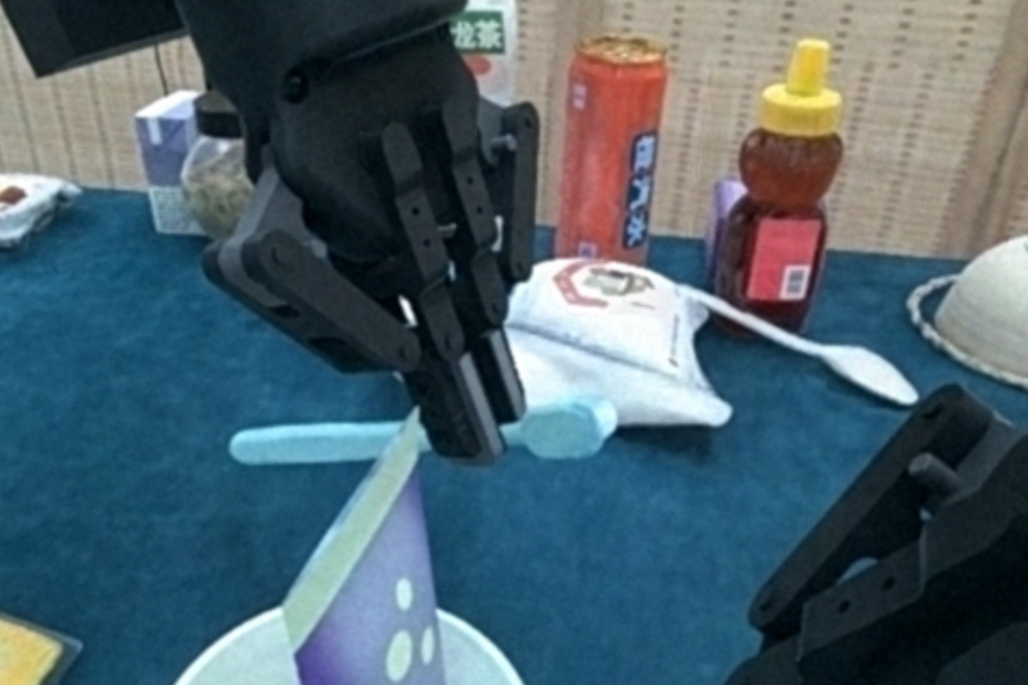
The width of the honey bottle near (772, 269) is 5.5 centimetres.
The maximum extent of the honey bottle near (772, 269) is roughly 10.5 centimetres.
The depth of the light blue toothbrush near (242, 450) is 37.5 centimetres.
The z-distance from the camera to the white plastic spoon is 48.1 centimetres.
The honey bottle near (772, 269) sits 50.5 centimetres from the camera.
